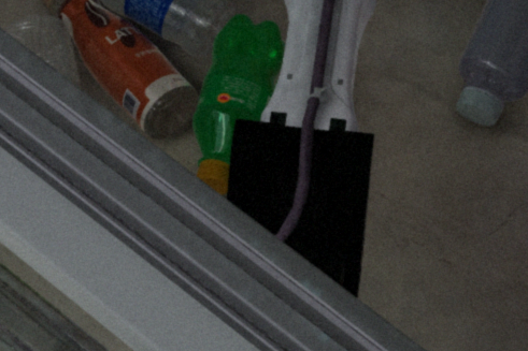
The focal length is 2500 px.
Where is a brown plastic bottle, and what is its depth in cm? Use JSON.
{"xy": [97, 32], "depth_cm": 214.3}
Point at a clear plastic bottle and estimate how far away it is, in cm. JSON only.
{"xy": [177, 16], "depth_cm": 215.2}
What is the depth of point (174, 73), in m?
2.11
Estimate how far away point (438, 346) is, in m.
2.02
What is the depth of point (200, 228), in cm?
95.7
